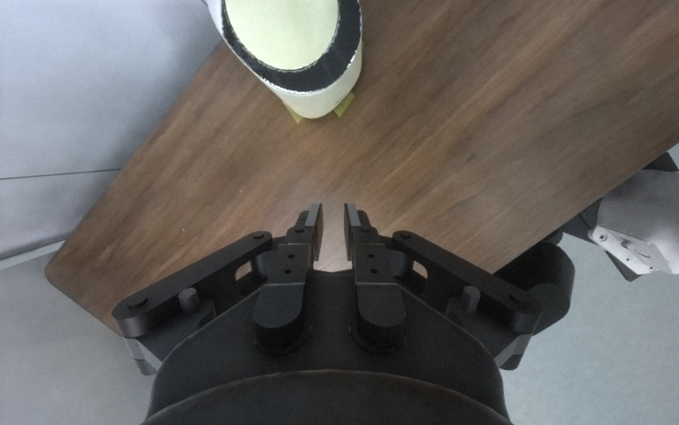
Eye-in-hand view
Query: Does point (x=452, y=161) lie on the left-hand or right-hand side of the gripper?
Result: Right.
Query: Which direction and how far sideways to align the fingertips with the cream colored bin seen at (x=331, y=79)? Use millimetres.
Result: 2 millimetres left.
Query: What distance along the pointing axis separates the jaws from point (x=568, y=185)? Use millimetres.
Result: 224 millimetres.
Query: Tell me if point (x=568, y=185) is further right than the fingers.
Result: Yes.
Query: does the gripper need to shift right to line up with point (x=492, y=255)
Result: Yes.
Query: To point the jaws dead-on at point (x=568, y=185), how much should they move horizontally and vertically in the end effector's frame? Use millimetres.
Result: 383 millimetres right and 43 millimetres down.
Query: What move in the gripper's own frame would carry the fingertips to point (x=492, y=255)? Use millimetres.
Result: 281 millimetres right, 169 millimetres down and 212 millimetres forward.
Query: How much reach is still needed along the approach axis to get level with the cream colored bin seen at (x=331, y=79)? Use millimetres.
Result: 129 millimetres.
